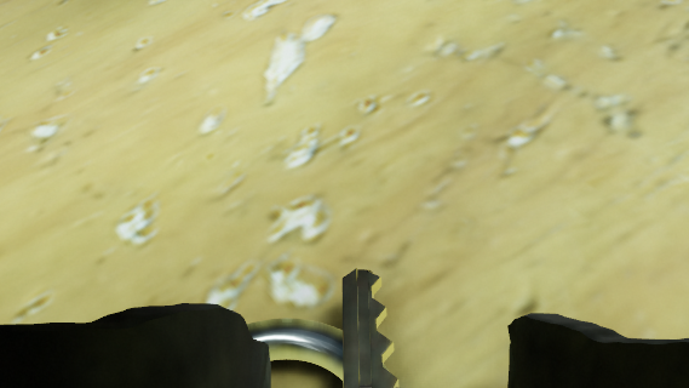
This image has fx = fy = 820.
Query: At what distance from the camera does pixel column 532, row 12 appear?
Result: 0.138 meters
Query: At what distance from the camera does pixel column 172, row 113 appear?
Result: 0.141 meters
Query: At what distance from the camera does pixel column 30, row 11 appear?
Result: 0.180 meters
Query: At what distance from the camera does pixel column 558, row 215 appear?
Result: 0.106 meters
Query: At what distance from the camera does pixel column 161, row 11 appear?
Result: 0.167 meters
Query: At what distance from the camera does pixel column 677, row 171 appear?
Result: 0.107 meters
